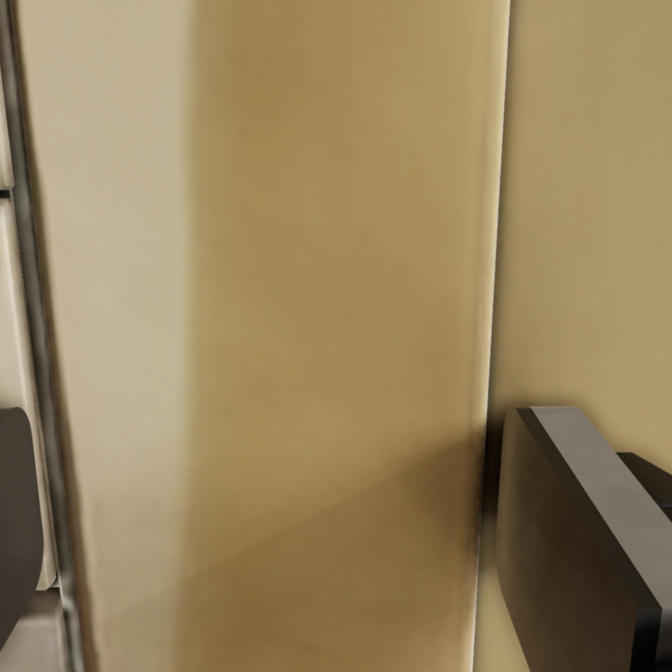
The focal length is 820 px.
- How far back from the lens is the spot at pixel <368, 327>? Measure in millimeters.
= 83
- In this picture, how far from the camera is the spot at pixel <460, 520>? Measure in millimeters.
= 88
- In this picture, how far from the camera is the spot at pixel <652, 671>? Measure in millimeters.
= 54
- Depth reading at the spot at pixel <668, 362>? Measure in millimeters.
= 91
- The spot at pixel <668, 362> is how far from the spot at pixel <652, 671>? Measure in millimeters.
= 44
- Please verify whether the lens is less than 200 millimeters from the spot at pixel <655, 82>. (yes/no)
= yes
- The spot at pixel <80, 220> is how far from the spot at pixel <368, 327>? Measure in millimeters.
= 32
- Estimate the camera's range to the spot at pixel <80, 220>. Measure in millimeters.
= 85
